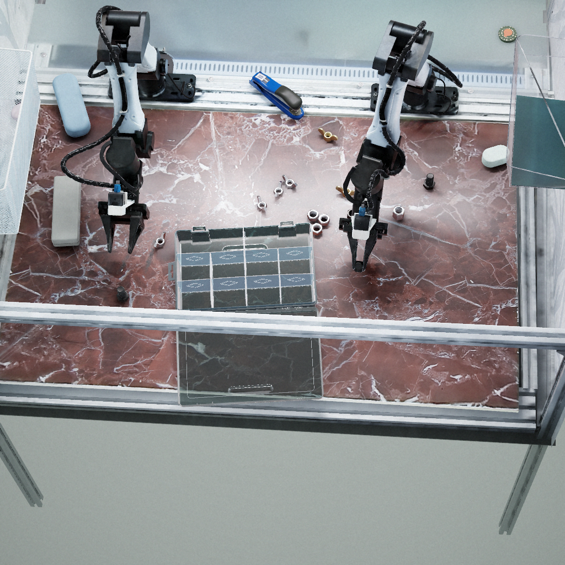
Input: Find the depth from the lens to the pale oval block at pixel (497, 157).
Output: I'd estimate 3.0m.
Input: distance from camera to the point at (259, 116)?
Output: 3.1m.
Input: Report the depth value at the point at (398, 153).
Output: The camera is 2.8m from the point at (398, 153).
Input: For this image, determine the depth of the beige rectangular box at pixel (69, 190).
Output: Approximately 3.0m.
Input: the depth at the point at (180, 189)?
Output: Its depth is about 3.0m.
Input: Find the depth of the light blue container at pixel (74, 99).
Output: Around 3.1m.
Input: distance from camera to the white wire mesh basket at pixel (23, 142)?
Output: It's roughly 2.7m from the lens.
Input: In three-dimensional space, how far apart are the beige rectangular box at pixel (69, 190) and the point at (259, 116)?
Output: They're about 0.5m apart.
